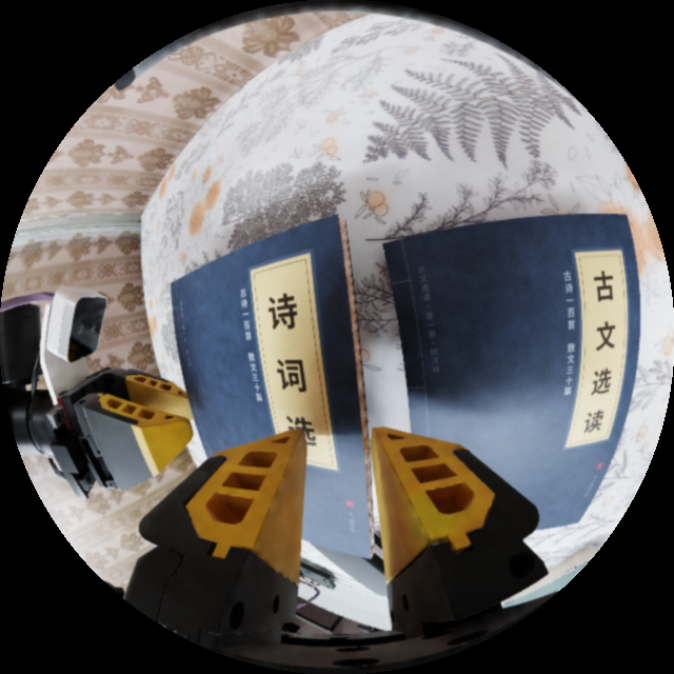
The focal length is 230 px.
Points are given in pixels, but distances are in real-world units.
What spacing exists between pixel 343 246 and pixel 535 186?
0.364 feet

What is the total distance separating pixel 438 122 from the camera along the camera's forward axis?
0.279 feet

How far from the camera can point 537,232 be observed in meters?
0.062

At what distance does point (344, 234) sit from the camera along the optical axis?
82mm

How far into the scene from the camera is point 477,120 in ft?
0.240

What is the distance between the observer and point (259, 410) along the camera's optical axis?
0.351 ft

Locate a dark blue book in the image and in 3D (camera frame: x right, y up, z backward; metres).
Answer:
[484,357], at (0.063, -0.009, -0.085)

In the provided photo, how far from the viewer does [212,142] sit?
0.584 ft

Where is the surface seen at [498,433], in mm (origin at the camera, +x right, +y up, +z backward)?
(77, -46, -86)

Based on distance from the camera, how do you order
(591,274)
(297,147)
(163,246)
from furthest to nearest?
(163,246) → (297,147) → (591,274)

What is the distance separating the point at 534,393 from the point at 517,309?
39mm

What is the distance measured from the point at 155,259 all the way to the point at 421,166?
0.407 meters

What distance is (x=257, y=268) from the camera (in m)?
0.095

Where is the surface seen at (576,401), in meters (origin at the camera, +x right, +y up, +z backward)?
(0.110, -0.030, -0.063)

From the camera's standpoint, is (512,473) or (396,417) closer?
(512,473)

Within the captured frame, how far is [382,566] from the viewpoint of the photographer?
14.9 centimetres

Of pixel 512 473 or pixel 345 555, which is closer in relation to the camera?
pixel 512 473

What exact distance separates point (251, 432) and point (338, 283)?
9.1cm
